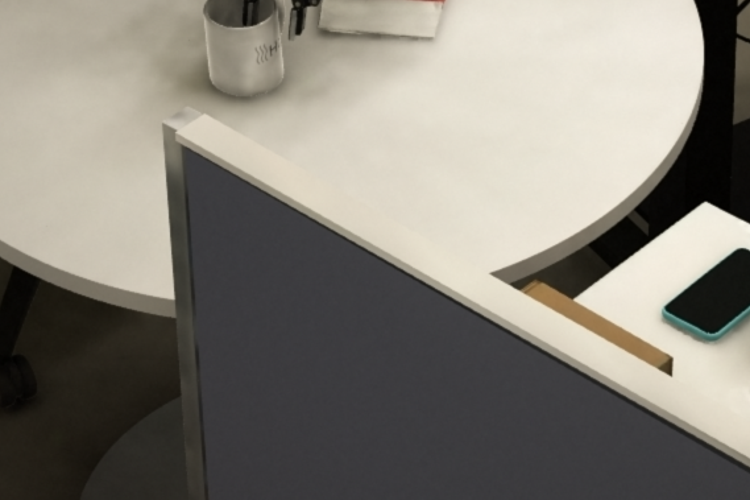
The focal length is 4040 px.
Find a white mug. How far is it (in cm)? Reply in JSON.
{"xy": [233, 42], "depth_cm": 439.8}
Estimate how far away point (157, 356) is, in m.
5.23
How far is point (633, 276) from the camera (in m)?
4.20
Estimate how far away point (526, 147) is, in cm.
437.1
